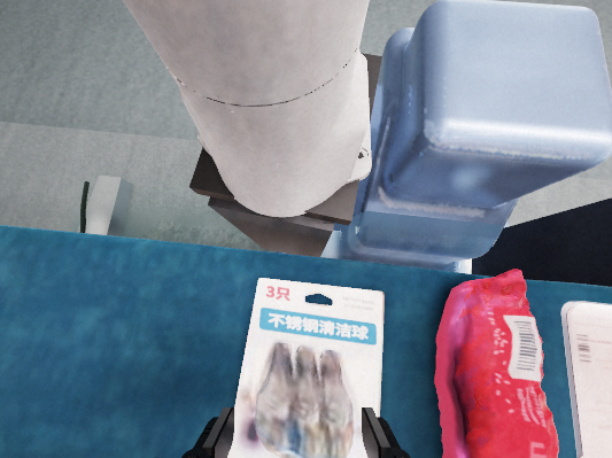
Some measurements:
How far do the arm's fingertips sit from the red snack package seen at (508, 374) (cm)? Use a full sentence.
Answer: The fingertips are 15.5 cm from the red snack package seen at (508, 374).
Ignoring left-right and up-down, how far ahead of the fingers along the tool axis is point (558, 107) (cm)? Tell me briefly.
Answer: 5.2 cm or so.
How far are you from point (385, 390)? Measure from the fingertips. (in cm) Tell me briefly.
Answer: It measures 9.8 cm.
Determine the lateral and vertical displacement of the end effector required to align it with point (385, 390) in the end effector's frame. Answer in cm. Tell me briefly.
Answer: The gripper should go 7.9 cm right and 1.2 cm down.
